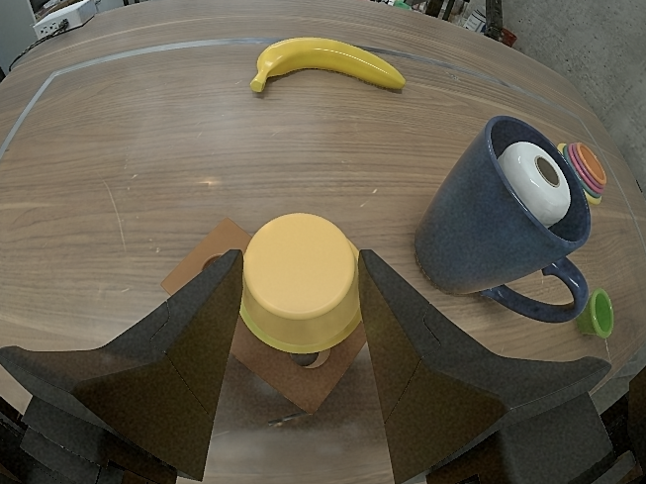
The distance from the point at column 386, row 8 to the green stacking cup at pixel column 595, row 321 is 62.1 centimeters.
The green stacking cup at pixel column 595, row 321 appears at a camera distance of 17.2 centimeters.
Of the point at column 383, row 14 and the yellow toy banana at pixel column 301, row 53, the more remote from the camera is the point at column 383, row 14.
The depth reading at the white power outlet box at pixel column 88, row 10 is 29.7 centimeters.
